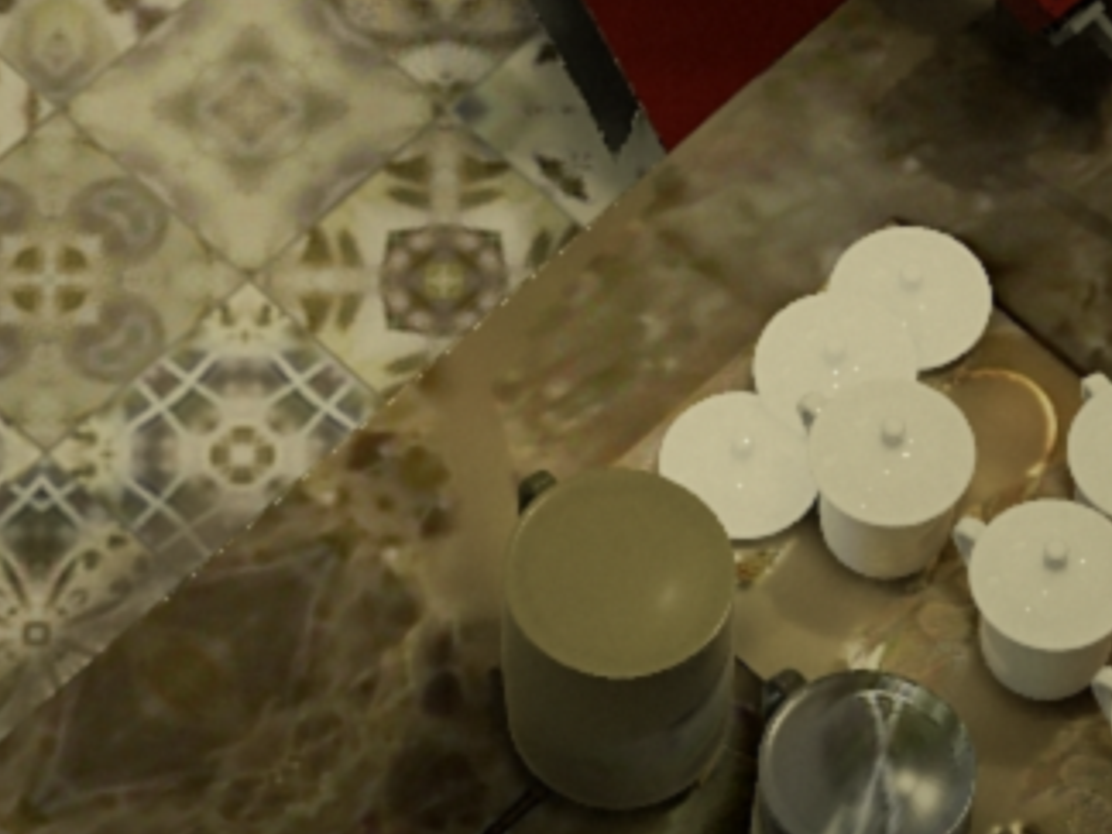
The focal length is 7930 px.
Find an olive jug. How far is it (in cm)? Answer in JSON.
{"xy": [633, 712], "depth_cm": 449.0}
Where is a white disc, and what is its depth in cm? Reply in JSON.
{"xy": [890, 276], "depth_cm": 474.7}
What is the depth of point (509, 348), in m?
4.767
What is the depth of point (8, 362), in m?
5.683
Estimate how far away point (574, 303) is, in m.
4.781
